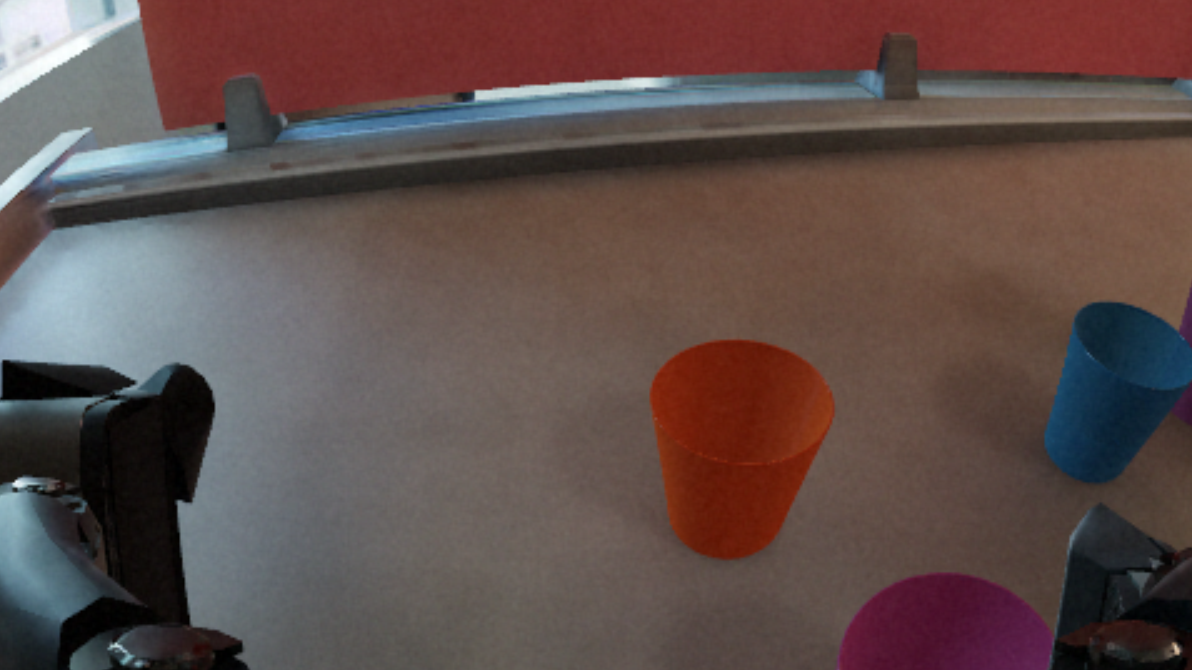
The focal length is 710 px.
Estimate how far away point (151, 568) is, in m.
0.06
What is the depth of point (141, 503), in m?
0.06
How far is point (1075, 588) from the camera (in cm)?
6.9
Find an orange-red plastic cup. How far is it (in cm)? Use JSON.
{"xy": [740, 416], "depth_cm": 34.0}
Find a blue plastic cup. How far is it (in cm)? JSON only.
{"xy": [1148, 358], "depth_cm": 32.9}
